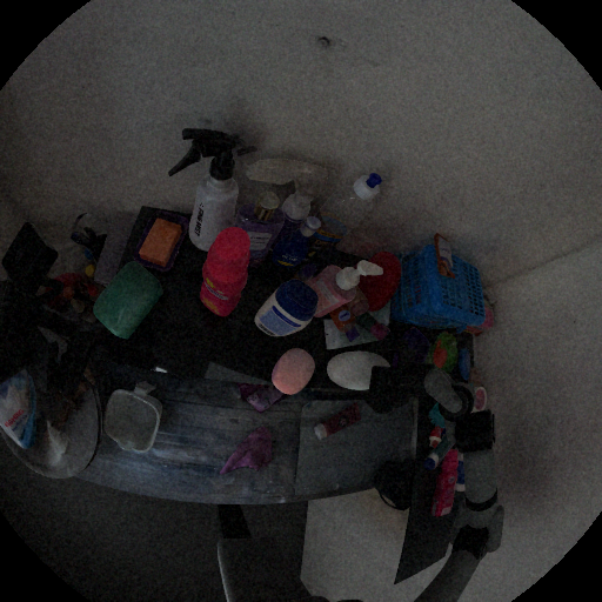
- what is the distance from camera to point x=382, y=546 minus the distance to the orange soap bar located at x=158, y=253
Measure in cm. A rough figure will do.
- approx. 34 centimetres
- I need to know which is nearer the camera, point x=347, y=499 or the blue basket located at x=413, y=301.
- the blue basket located at x=413, y=301
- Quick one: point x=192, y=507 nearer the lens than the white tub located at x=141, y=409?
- nope
